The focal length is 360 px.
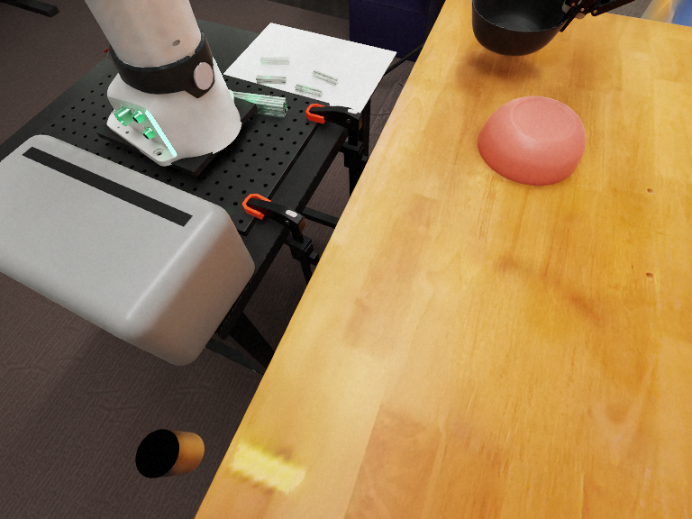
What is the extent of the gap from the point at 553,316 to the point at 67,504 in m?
1.343

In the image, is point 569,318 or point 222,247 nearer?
point 222,247

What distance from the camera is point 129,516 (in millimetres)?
996

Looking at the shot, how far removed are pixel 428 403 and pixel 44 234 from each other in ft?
1.500

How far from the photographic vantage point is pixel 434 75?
71.9 cm

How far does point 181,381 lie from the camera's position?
1166 millimetres

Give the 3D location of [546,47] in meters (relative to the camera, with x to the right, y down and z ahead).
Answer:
(0.422, -0.446, 0.754)

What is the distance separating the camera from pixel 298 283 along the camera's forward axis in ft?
4.341

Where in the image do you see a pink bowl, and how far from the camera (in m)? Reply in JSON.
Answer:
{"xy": [524, 137], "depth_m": 0.548}

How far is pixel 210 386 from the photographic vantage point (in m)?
1.157

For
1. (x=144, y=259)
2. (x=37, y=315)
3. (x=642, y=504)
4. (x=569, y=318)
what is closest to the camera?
(x=144, y=259)

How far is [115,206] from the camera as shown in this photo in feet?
1.254

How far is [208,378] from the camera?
116.8 cm

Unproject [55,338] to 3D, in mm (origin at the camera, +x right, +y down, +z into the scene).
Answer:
(-1011, 274, 1246)

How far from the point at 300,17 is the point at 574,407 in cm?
244.8

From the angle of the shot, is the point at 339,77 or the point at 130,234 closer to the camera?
the point at 130,234

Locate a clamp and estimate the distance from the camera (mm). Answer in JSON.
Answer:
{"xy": [353, 116], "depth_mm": 598}

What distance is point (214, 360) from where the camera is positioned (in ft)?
3.922

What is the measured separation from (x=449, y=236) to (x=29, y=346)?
1466mm
